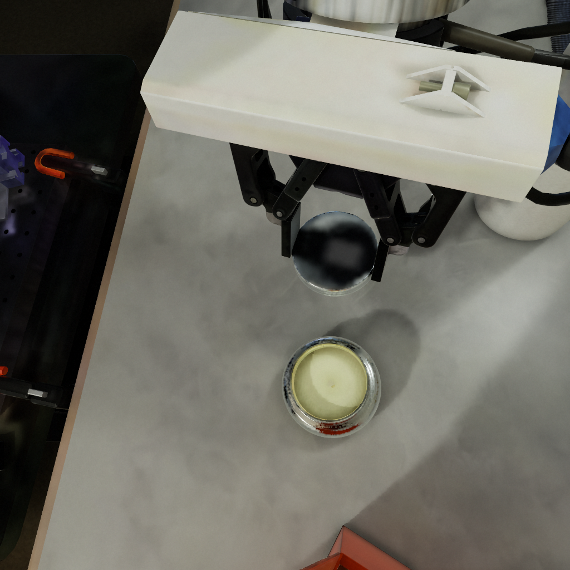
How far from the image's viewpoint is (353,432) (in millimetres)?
359

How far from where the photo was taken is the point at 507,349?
39.2cm

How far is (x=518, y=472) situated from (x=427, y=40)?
32.6 centimetres

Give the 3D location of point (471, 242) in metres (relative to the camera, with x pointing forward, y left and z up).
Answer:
(0.426, -0.172, 0.039)

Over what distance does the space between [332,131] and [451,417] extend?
30.9 cm

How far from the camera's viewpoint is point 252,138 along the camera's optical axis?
162 mm

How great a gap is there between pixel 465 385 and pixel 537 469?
0.263 ft

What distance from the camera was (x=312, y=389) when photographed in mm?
361

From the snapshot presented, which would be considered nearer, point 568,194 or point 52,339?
point 568,194

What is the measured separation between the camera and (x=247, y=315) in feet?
1.42

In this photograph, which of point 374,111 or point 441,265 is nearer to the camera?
point 374,111

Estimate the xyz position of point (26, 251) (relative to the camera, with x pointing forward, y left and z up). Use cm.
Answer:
(48.8, 27.3, 3.6)

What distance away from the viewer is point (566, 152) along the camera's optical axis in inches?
5.67

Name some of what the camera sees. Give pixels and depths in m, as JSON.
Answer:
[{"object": "silver lid", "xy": [324, 244], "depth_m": 0.336}, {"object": "silver container", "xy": [345, 401], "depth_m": 0.355}]

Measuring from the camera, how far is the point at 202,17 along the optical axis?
6.52 inches

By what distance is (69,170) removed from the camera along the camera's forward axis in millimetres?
510

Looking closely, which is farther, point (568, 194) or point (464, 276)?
point (464, 276)

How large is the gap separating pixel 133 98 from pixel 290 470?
48.0 centimetres
